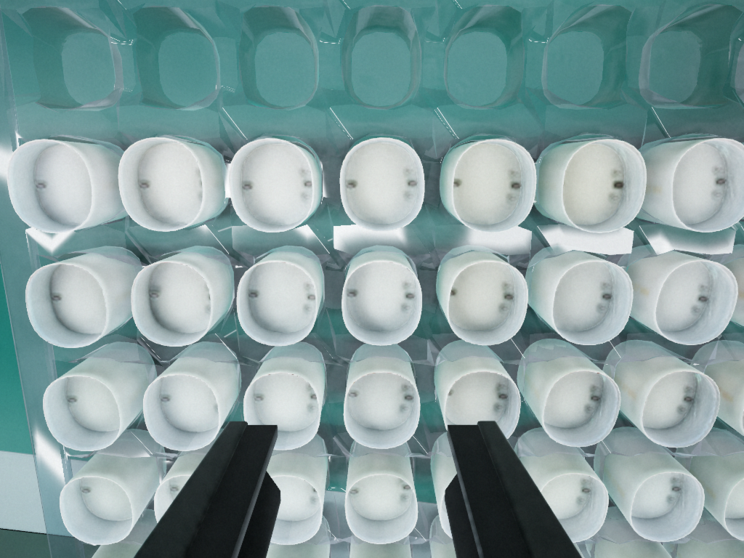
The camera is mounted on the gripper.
How far does the hand need to go straight ahead to be even with the point at <22, 476>? Use mm.
Answer:
93
How far does the hand need to go straight ahead to be even with the point at <577, 493>? Use mm.
Answer:
64
How far does the hand need to go straight ahead to be even with the white container at <389, 423>? Use mm.
Answer:
63
How far does the hand need to go straight ahead to be even with the point at <578, 184>? Use mm.
Answer:
65
Work out how much the end effector should move sideways and vertically to point at the point at <578, 184>. Use mm. Count left and down as positive.
Answer:
-74, -65
The white container at <389, 423>, left or right of the fingertips, and how much? Use mm. Positive means left.
Answer:
-9
